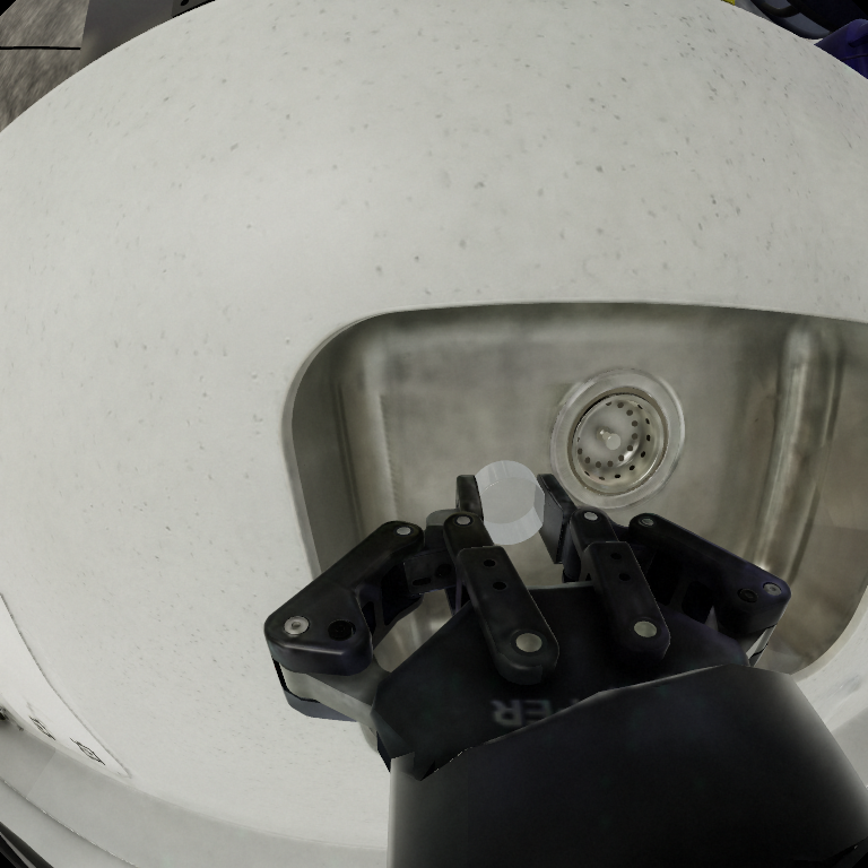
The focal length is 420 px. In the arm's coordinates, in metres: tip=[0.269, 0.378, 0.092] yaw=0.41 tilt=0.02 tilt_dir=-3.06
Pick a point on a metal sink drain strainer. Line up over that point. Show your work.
Metal sink drain strainer: pixel (615, 432)
Where the gripper would land: (478, 418)
Offset right in the image ≈ 0.120 m
Offset up in the image ≈ -0.020 m
Image right, in the arm's axes = (cos(yaw), sin(yaw)) = (cos(0.41), sin(0.41)) = (0.917, 0.399)
Image up, in the arm's axes = (-sin(yaw), cos(yaw)) = (-0.399, 0.917)
Move = offset right · image right + offset up · image up = 0.120 · (0.917, 0.399) + (-0.020) · (-0.399, 0.917) = (0.118, 0.030) m
New position = tip + move = (0.269, 0.378) + (0.118, 0.030) = (0.387, 0.408) m
Length of the move = √(0.118² + 0.030²) = 0.122 m
Lined up to begin with (within 0.02 m)? 0.122 ≥ 0.02, so no
